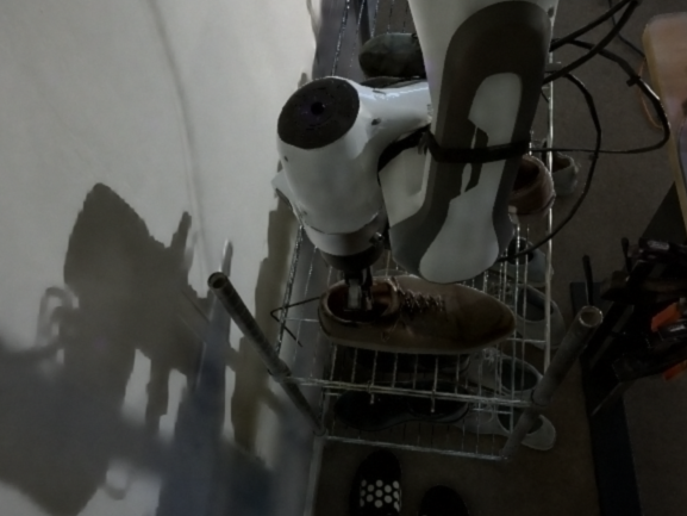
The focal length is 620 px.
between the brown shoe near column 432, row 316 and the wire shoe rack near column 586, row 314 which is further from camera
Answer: the brown shoe
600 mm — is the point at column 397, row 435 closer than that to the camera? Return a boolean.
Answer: false
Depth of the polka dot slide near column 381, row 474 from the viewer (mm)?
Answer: 1343 mm
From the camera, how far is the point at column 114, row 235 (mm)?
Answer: 524 mm
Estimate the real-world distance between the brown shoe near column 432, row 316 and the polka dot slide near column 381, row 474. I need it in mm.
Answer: 632 mm
